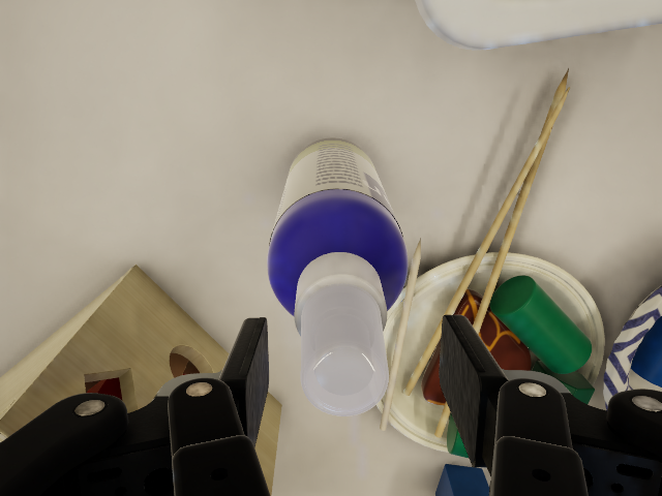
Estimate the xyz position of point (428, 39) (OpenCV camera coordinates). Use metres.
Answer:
(0.049, -0.105, 0.254)

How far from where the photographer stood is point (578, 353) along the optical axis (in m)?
0.285

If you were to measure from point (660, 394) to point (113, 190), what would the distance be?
268mm

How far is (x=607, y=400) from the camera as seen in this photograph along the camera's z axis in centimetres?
29.6

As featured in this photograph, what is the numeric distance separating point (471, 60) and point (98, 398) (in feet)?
0.775

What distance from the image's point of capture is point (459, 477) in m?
0.345

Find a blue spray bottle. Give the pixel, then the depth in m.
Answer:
(350,242), 0.151 m

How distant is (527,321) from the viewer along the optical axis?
0.902ft

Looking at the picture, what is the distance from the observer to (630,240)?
296mm

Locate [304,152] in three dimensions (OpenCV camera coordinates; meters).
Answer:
(-0.013, -0.048, 0.253)

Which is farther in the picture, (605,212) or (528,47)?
(605,212)

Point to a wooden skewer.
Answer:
(488, 296)

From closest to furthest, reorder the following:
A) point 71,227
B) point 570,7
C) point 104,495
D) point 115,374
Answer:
1. point 104,495
2. point 570,7
3. point 115,374
4. point 71,227

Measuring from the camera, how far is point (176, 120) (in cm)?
26.7

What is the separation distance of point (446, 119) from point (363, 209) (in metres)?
0.134

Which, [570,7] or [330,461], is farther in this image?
[330,461]

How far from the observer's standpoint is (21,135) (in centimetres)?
26.9

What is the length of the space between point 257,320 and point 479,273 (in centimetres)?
18.9

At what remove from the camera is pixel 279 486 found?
363mm
